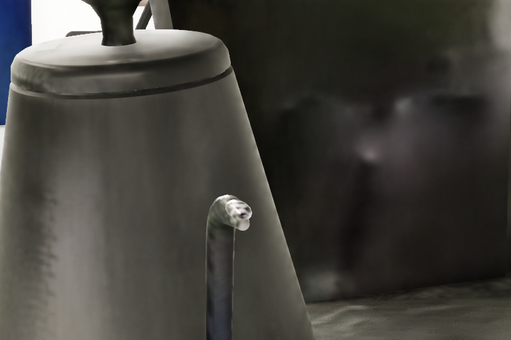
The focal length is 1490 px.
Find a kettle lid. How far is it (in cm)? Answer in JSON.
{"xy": [139, 67], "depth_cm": 50.9}
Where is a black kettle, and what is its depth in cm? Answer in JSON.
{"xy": [101, 329], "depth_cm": 51.8}
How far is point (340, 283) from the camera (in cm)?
85.6
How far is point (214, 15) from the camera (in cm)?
78.9
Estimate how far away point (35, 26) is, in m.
1.900
